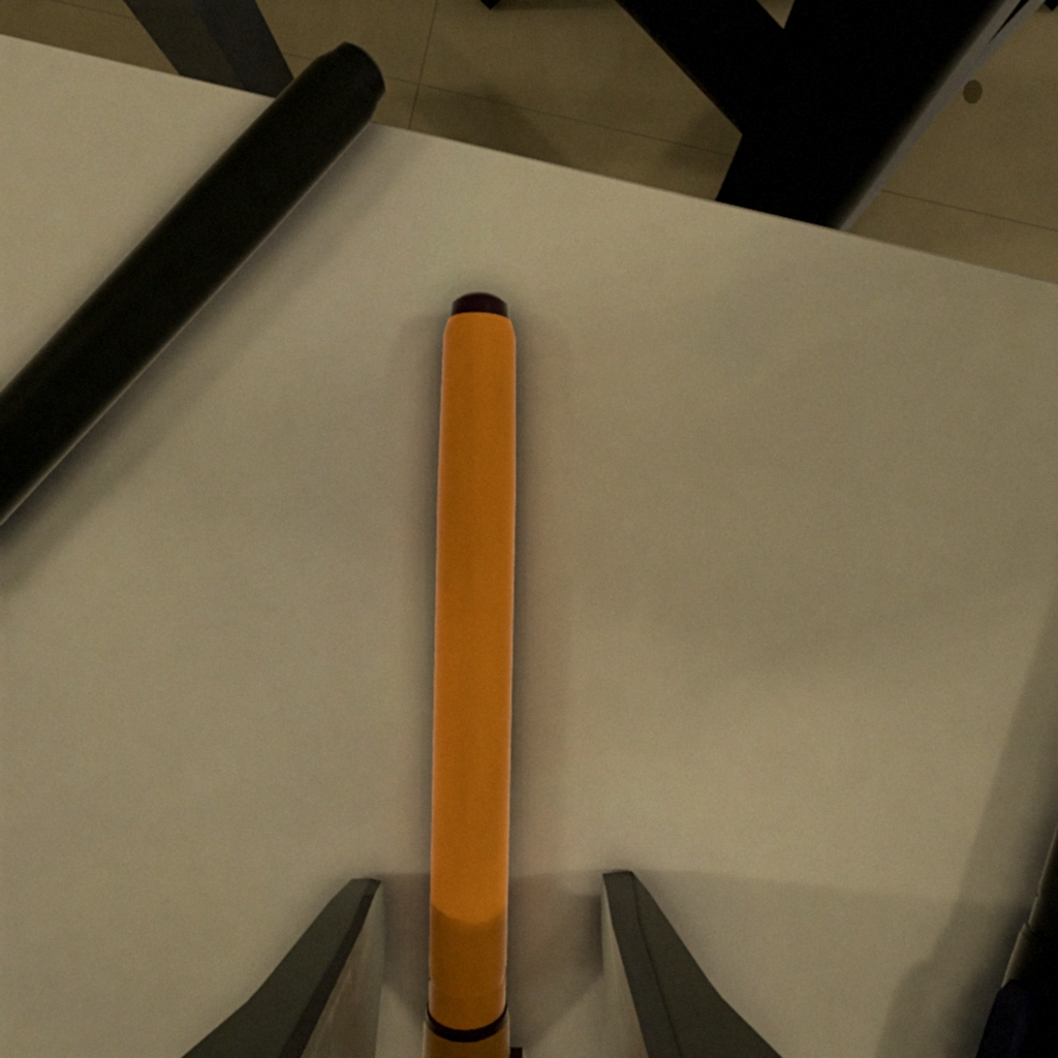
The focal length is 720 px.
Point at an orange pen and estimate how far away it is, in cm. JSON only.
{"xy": [492, 434], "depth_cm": 9.4}
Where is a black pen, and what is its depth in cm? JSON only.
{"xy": [182, 258], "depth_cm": 9.3}
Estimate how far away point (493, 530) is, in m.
0.094
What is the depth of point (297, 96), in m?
0.093
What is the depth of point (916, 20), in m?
0.306
